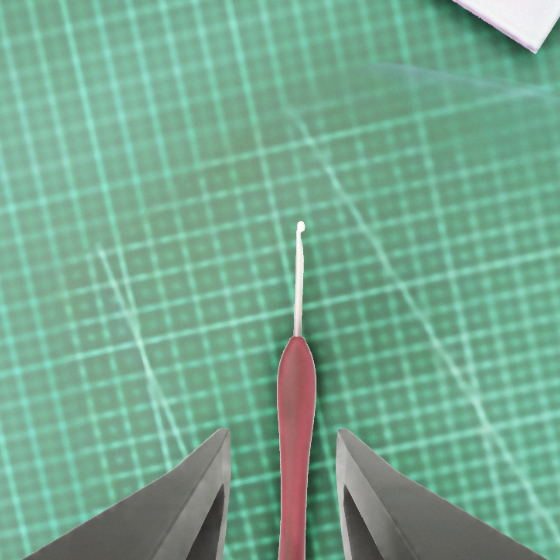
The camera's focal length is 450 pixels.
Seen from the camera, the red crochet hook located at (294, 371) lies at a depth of 13cm.
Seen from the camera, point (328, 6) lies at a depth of 14cm.
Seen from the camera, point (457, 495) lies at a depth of 14cm.
